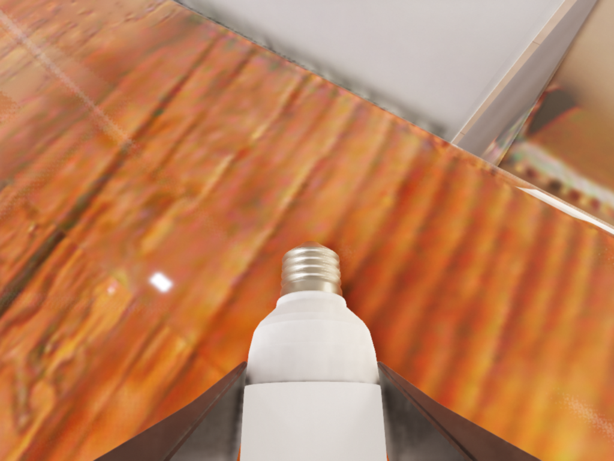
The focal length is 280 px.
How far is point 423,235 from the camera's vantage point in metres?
0.151

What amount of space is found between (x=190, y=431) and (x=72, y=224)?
15.3cm

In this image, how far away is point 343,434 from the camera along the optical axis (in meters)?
0.074

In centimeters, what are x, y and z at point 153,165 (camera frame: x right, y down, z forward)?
(-9.2, -3.9, 16.7)

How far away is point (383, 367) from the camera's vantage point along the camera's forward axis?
0.096m

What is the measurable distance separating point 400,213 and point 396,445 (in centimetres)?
10.7

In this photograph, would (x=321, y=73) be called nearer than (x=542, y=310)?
No

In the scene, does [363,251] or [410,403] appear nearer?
[410,403]

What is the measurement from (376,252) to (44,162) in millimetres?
204

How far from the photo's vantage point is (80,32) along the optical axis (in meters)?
0.201

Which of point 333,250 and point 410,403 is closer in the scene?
point 410,403

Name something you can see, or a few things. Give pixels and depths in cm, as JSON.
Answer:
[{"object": "white light bulb", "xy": [296, 397], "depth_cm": 7.8}]

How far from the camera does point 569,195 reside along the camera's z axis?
223mm

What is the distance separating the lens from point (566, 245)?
0.488 ft

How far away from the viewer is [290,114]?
0.177m

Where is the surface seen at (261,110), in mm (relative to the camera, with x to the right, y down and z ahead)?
(-29, -77, 178)

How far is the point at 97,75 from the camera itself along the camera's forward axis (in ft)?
0.619

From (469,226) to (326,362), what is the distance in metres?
0.117
